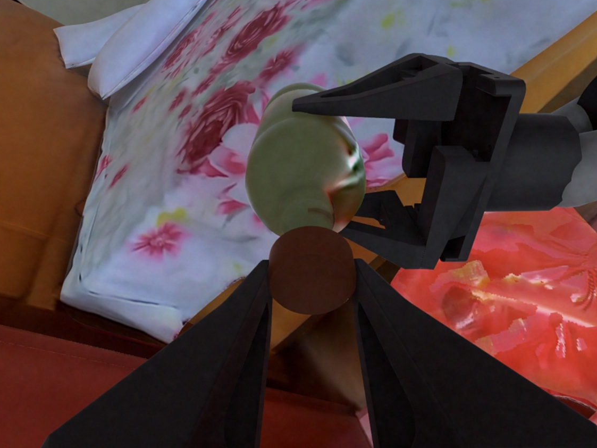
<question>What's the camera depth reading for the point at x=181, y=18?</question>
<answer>The point at x=181, y=18 sits about 850 mm away.</answer>
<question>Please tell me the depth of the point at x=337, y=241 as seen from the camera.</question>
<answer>It's about 106 mm away.</answer>
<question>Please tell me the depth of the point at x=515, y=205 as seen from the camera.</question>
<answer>The camera is 178 mm from the point at x=515, y=205.</answer>
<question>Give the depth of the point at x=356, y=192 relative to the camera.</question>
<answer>Somewhere near 152 mm.</answer>
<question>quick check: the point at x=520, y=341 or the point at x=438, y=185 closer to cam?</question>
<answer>It looks like the point at x=438, y=185 is nearer.</answer>
